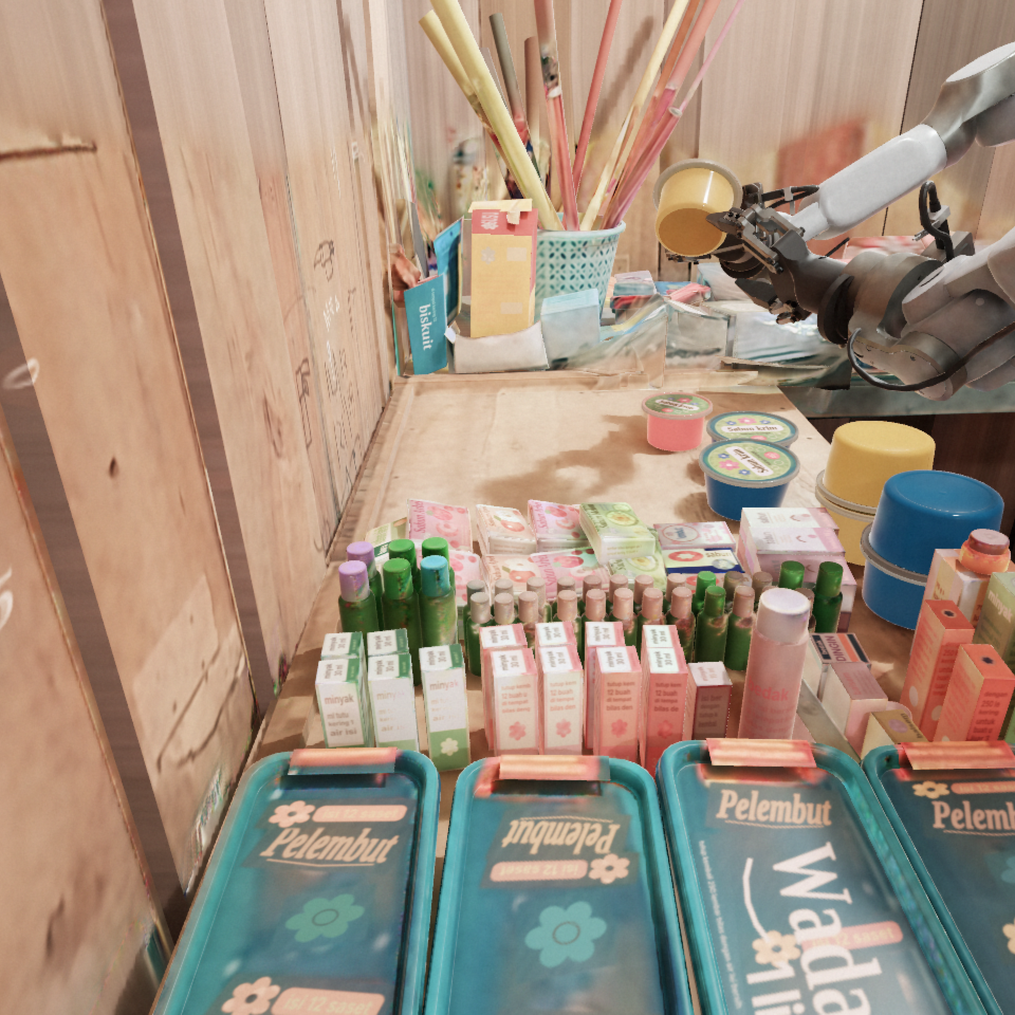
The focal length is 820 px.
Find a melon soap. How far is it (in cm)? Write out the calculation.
Pixel: (612, 540)
Endpoints: (585, 535), (644, 524)
Size in the image = √((644 − 585)² + (535 − 524)²) = 60 px
Physical size ≈ 5.9 cm
Distance from the camera = focal length × physical size / size in the image = 820 × 5.9 / 60 = 80.6 cm
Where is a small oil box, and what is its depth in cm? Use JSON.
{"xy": [333, 689], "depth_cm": 56.8}
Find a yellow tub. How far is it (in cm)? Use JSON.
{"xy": [681, 209], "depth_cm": 86.5}
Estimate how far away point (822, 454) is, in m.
1.117
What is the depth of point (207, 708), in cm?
59.7
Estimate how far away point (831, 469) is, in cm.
85.8
